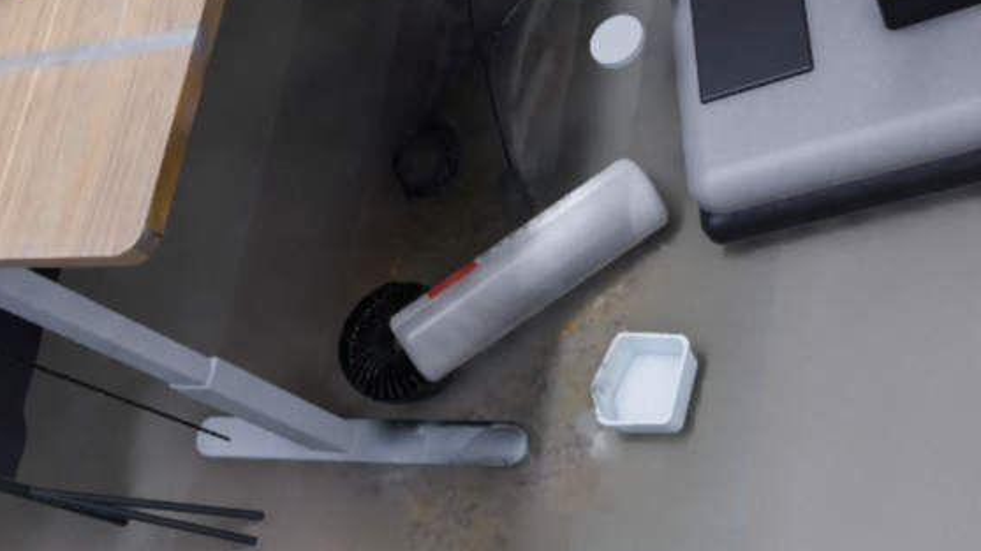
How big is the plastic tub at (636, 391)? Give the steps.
Real span ~ 14.3 cm
Edges: (592, 382), (693, 382)
Apparent span = 693 - 592 = 101 px
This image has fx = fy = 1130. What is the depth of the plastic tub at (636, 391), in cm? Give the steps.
Distance = focal length * real span / apparent span = 1130 * 14.3 / 101 = 160.0 cm
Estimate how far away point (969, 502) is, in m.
1.39
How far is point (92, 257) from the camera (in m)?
1.03
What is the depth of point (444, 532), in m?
1.76
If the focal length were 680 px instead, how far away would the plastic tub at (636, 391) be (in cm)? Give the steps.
Distance = focal length * real span / apparent span = 680 * 14.3 / 101 = 96.3 cm
